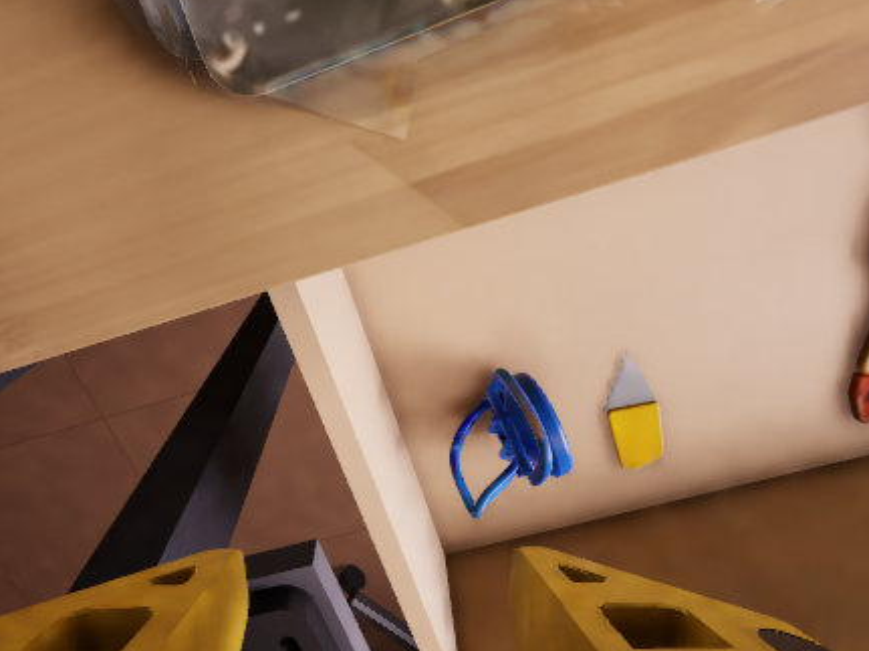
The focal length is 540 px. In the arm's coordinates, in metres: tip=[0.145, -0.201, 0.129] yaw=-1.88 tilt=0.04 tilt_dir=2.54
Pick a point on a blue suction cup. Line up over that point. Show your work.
Blue suction cup: pixel (525, 410)
Where the gripper would land: (383, 259)
Offset right in the picture ≈ 0.065 m
Offset up in the picture ≈ -0.056 m
Picture right, in the arm's axes = (cos(yaw), sin(yaw)) = (cos(-1.88), sin(-1.88)) = (-0.304, -0.953)
Picture up, in the arm's axes = (-sin(yaw), cos(yaw)) = (0.953, -0.304)
Move = offset right × picture right + offset up × picture up = 0.065 × (-0.304, -0.953) + (-0.056) × (0.953, -0.304) = (-0.073, -0.045) m
Goal = tip + move = (0.145, -0.201) + (-0.073, -0.045) = (0.072, -0.246) m
Distance to move = √((-0.073)² + (-0.045)²) = 0.086 m
Already lined up (within 0.02 m)? 0.086 ≥ 0.02, so no
